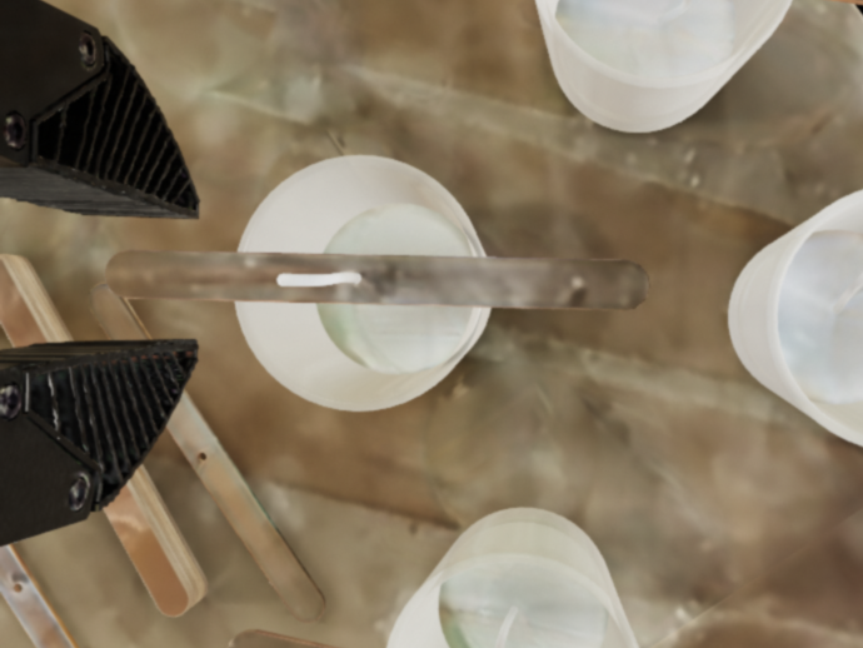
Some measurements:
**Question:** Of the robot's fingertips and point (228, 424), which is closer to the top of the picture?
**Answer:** The robot's fingertips.

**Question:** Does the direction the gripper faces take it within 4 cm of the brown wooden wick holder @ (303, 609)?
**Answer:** No.

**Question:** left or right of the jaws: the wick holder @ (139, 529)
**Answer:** Left.

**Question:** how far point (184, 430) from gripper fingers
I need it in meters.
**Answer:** 0.09 m.

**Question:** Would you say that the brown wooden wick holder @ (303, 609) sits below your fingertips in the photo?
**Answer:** Yes.

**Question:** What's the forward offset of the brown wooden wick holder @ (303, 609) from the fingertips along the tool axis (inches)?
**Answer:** 3 in.

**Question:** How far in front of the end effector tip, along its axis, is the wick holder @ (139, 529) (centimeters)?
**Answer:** 7 cm.

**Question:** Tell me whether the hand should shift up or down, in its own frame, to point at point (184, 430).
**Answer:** Down.

